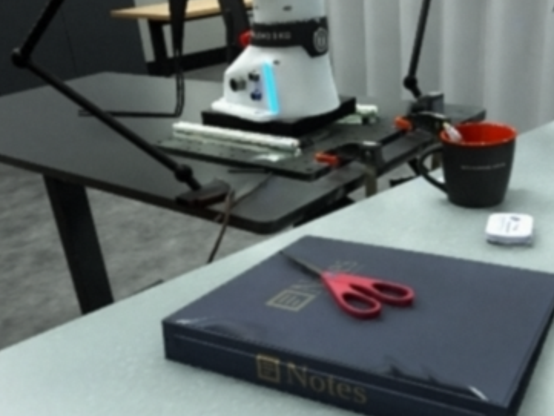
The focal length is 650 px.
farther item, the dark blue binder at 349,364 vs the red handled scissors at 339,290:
The red handled scissors.
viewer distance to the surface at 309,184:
904 millimetres.
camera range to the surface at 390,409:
452 millimetres.
